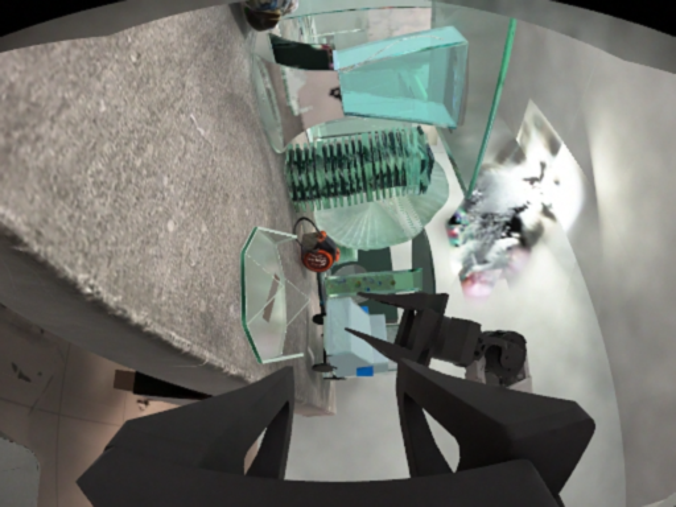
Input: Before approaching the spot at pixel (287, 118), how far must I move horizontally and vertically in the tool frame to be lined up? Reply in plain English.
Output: Aligning the claw with the spot at pixel (287, 118) in gripper coordinates takes 7.6 centimeters to the left and 17.4 centimeters up.
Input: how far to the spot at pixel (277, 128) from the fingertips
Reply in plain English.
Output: The gap between the jaw tips and the spot at pixel (277, 128) is about 41.1 centimeters.
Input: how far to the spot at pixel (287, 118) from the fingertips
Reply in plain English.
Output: The gap between the jaw tips and the spot at pixel (287, 118) is about 40.2 centimeters.
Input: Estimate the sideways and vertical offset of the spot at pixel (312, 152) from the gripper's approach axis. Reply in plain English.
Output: The sideways and vertical offset from the gripper's axis to the spot at pixel (312, 152) is 4.5 centimeters to the left and 12.9 centimeters up.
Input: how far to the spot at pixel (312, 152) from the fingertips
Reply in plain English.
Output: The gap between the jaw tips and the spot at pixel (312, 152) is about 44.2 centimeters.
